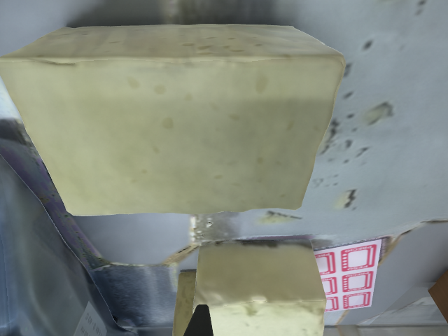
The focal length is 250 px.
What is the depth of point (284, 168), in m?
0.10
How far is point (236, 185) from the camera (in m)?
0.10
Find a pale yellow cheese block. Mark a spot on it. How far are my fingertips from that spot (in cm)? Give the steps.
Where the fingertips would meet: pixel (203, 313), depth ~ 11.2 cm
Pale yellow cheese block: pixel (191, 111), depth ~ 8.2 cm
Forward = object depth - fingertip depth = 8.2 - 11.2 = -3.0 cm
Right of the fingertips ~ -0.1 cm
Down from the fingertips ~ -8.4 cm
Straight-line distance = sqrt(forward**2 + right**2 + down**2) = sqrt((-3.0)**2 + (-0.1)**2 + (-8.4)**2) = 8.9 cm
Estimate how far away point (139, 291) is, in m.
0.30
